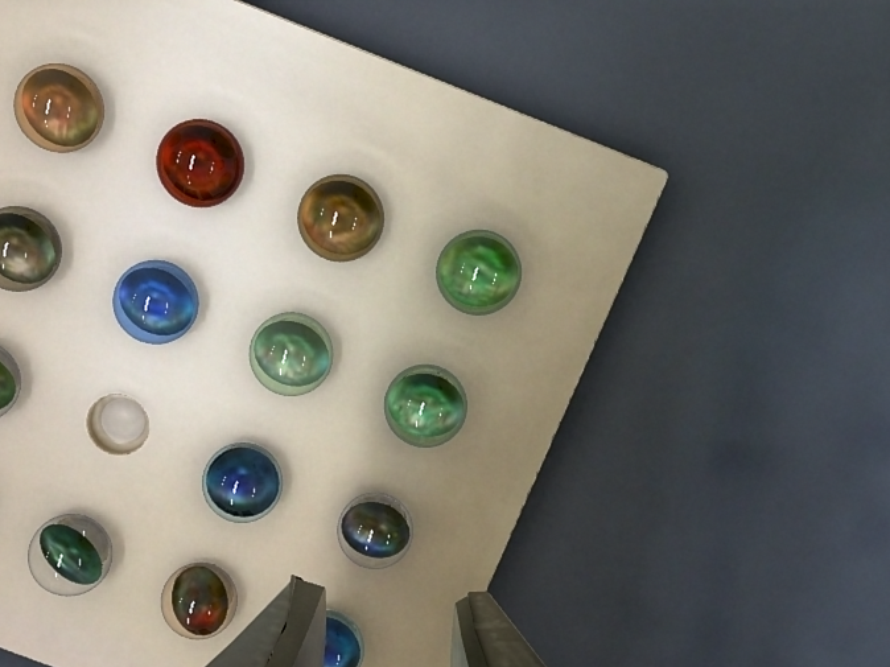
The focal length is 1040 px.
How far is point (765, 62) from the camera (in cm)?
17.5
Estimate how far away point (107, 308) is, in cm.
18.1
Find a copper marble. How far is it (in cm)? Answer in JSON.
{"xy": [71, 108], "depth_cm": 16.4}
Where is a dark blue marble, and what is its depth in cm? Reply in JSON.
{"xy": [250, 478], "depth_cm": 17.6}
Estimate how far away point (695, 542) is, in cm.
19.4
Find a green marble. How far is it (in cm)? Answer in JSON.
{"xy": [289, 349], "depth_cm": 17.0}
